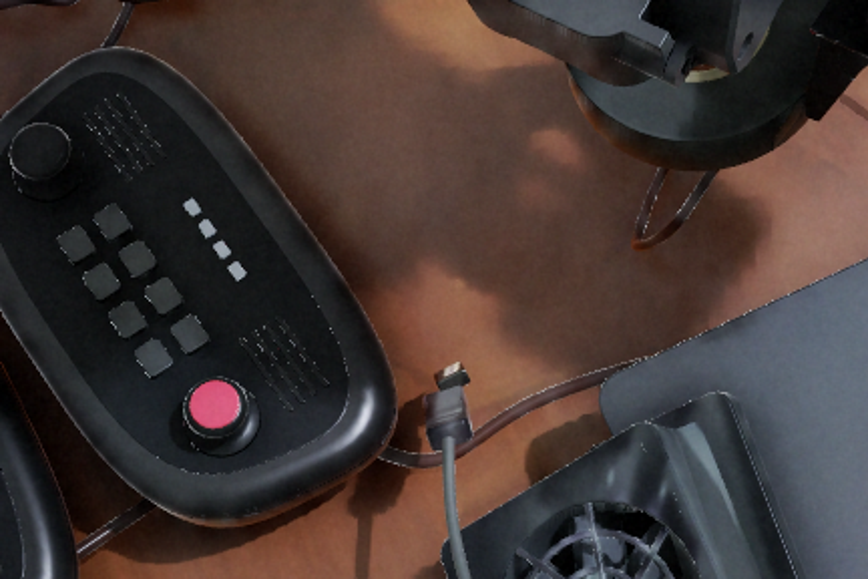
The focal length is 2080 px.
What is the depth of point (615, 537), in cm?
53.0
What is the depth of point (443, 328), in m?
0.621
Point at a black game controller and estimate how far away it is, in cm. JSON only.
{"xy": [209, 391], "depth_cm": 56.5}
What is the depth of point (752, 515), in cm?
54.0
